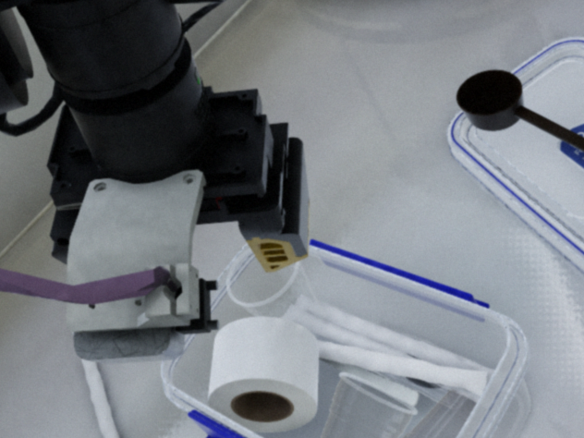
Query: I need to know which is nearer the camera, the spot at [298, 392] or the black long scoop at pixel [496, 91].
Result: The spot at [298, 392]
Query: How far from the camera would you say the spot at [445, 203] is? (Unit: millimeters)
Result: 643 millimeters
Query: Camera-to-long thin white roll at pixel [344, 352] range? (Unit: millimeters)
Result: 579 millimeters
Query: Determine whether the spot at [291, 115] is positioned at a distance of less than 1000 millimeters from the camera. Write 1 for yes and 0 for no.
Result: 1
Query: Find the real distance, not the image one, between the black long scoop at pixel [496, 91] and the long thin white roll at pixel [344, 352]. (Unit: millimeters)
Result: 213 millimeters
